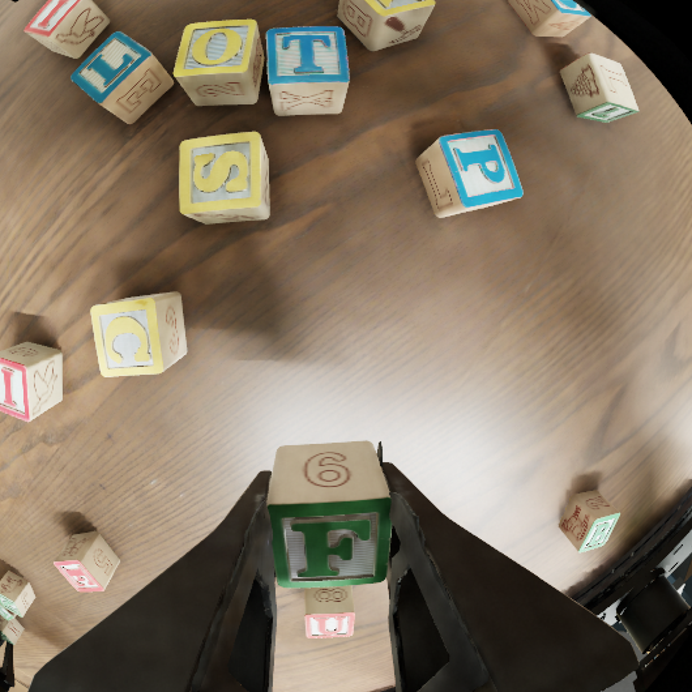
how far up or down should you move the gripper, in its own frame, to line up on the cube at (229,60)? Up: 0.136 m.
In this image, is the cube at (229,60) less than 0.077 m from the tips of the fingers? No.
